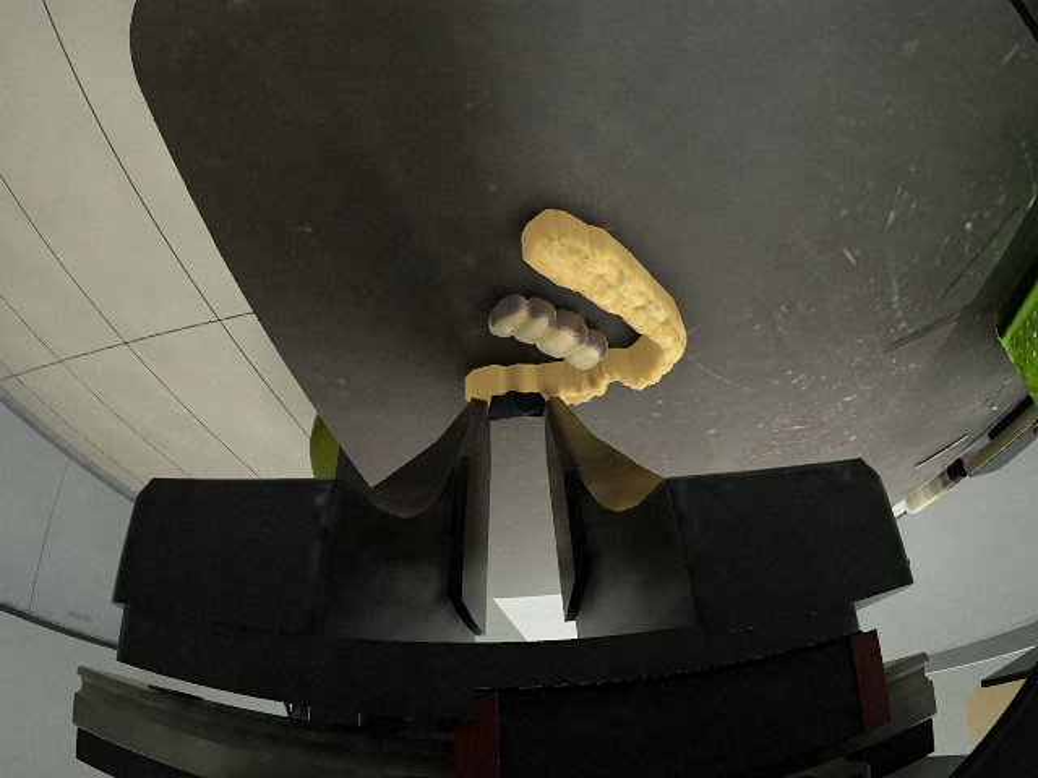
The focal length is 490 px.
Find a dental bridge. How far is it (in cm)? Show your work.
Position in the image: (563, 342)
Opposite edges: (541, 349), (558, 309)
Size in the image = sqrt((558 - 541)^2 + (349 - 309)^2) = 43 px
Physical size: about 1.2 cm
Depth = focal length * physical size / size in the image = 490 * 1.2 / 43 = 13.7 cm
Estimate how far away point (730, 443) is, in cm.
20.5
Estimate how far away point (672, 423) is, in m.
0.187
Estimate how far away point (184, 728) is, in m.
0.028
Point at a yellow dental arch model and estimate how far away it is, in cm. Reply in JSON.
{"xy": [613, 269], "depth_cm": 10.7}
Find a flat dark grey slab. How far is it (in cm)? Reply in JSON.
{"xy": [1027, 428], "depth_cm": 19.3}
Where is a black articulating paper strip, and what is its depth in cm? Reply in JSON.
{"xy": [531, 404], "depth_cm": 14.5}
